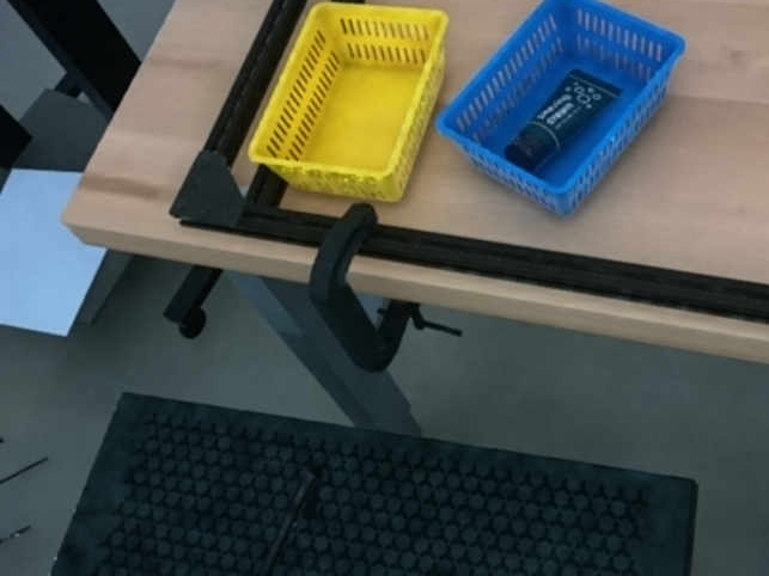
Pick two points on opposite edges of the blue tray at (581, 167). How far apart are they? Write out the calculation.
Actual span ≈ 15.3 cm
Opposite edges: (494, 177), (628, 13)
Span in pixels = √((628 - 494)² + (177 - 13)²) = 212 px
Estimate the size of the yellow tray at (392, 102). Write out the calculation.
Actual span ≈ 15.3 cm
Opposite edges: (319, 191), (383, 6)
Span in pixels = √((383 - 319)² + (191 - 6)²) = 196 px
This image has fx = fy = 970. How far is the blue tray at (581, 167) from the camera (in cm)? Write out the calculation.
Depth = focal length · actual span / span in pixels = 970 · 15.3 / 212 = 70.0 cm
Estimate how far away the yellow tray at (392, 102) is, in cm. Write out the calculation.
Depth = focal length · actual span / span in pixels = 970 · 15.3 / 196 = 75.7 cm
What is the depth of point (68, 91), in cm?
192.5
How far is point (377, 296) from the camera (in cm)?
127.2
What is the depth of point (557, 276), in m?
0.65
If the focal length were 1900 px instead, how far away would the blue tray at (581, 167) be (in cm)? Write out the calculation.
Depth = focal length · actual span / span in pixels = 1900 · 15.3 / 212 = 137.1 cm
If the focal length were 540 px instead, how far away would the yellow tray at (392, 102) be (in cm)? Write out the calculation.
Depth = focal length · actual span / span in pixels = 540 · 15.3 / 196 = 42.2 cm
